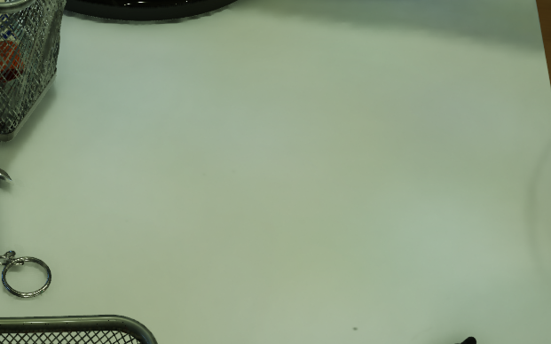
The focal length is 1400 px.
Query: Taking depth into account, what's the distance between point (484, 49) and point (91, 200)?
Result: about 293 millimeters
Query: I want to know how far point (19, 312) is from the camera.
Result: about 709 millimeters
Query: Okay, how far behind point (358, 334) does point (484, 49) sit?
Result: about 186 millimeters
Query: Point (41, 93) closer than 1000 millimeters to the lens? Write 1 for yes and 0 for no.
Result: 1
